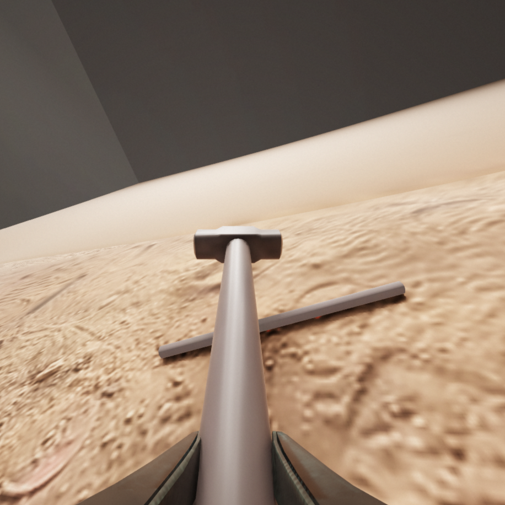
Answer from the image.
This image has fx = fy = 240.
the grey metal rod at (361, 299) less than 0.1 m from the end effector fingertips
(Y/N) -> N
